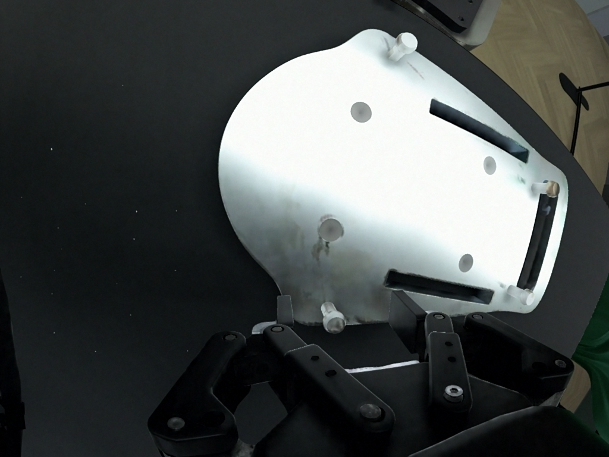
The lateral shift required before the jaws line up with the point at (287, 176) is 1 inch to the left.
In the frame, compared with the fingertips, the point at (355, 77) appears higher.
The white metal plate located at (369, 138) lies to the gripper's right.
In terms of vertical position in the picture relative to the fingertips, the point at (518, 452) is further down.
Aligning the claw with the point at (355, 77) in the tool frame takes 0 inches to the right and 5 inches up.
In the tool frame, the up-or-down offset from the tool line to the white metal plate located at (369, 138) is 4 inches up.
